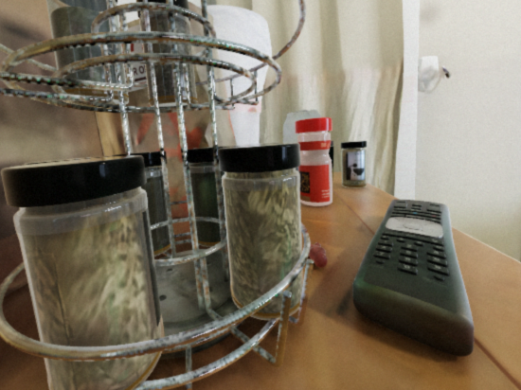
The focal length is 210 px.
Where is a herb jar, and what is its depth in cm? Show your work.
Location: (355, 173)
Edge pixels: (353, 148), (353, 188)
Size in the image = 188 - 148 = 40 px
Real size ≈ 7.7 cm
Depth = focal length × real size / size in the image = 210 × 7.7 / 40 = 40.4 cm
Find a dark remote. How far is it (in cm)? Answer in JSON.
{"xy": [403, 261], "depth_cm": 13.0}
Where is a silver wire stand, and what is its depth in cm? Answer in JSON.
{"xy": [193, 274], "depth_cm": 16.3}
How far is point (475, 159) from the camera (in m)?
1.02
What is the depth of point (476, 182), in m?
1.03
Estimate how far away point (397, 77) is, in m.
0.90
